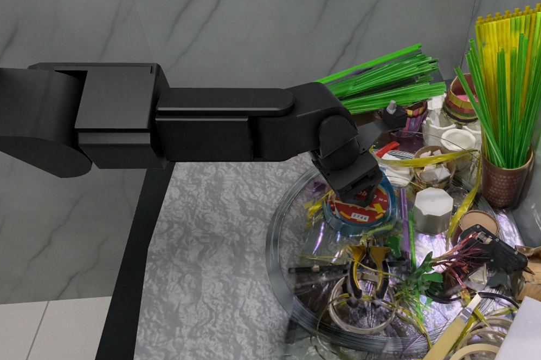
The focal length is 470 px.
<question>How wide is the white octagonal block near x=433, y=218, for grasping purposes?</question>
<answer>I'd estimate 2.1 in.</answer>
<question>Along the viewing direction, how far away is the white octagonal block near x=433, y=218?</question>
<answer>It's about 26.7 in away.</answer>
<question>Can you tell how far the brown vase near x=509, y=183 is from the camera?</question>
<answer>26.9 in, roughly.</answer>
